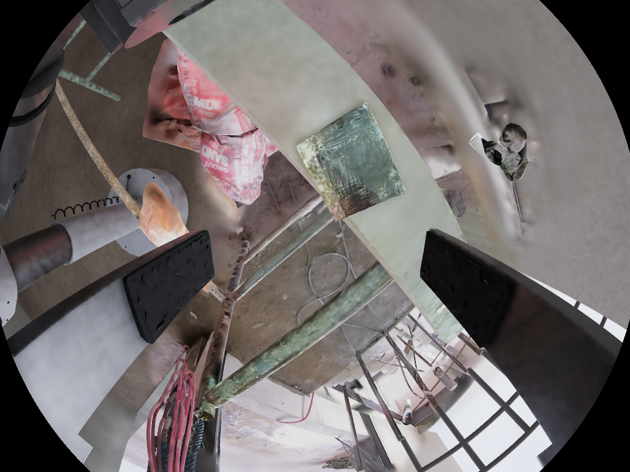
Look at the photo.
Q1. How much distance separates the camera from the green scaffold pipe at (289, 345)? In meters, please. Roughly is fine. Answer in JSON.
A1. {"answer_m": 0.31}

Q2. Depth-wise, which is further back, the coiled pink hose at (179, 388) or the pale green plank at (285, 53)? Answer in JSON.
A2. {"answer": "coiled pink hose"}

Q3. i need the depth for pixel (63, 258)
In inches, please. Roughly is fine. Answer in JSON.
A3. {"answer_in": 15}

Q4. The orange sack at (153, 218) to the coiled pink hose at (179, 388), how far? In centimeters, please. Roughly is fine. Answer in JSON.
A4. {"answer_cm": 88}

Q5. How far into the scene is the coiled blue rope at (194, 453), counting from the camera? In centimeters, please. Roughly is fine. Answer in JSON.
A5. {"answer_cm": 62}

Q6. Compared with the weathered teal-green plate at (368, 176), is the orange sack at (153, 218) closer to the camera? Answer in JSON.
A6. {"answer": false}

